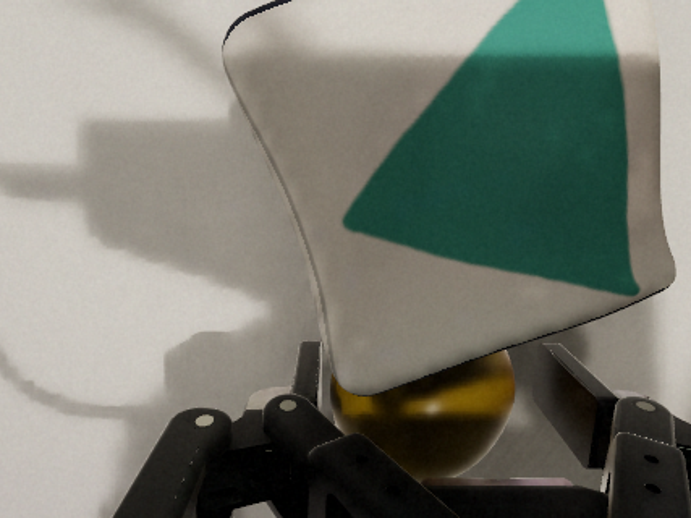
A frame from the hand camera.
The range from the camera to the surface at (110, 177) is 165 mm.
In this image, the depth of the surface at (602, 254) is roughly 95 mm.
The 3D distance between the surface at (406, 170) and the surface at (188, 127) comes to 102 mm.
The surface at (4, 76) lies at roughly 156 mm from the camera.
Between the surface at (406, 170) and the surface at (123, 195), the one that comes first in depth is the surface at (406, 170).
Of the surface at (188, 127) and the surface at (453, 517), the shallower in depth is the surface at (453, 517).
